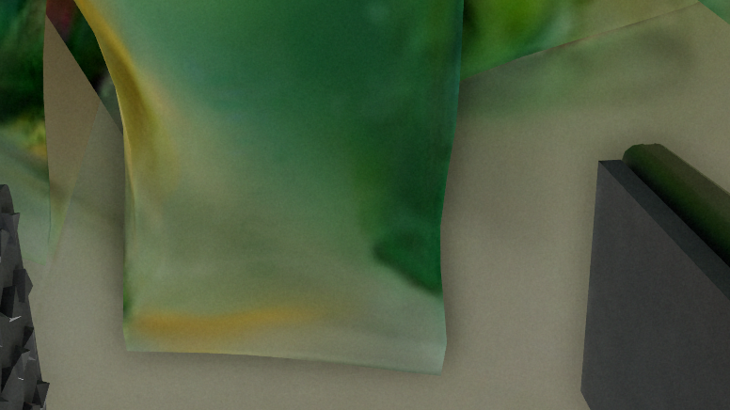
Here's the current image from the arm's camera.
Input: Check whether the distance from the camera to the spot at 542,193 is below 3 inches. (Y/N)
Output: N
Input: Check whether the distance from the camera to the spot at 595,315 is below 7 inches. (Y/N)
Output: Y
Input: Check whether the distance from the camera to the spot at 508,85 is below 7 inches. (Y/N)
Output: Y
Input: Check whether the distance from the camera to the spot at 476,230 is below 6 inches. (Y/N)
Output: Y
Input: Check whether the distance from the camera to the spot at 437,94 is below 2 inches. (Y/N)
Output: N
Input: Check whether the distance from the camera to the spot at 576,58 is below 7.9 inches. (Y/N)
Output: Y
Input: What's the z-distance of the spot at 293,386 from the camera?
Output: 5.0 inches
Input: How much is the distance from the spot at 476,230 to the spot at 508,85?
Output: 0.7 inches
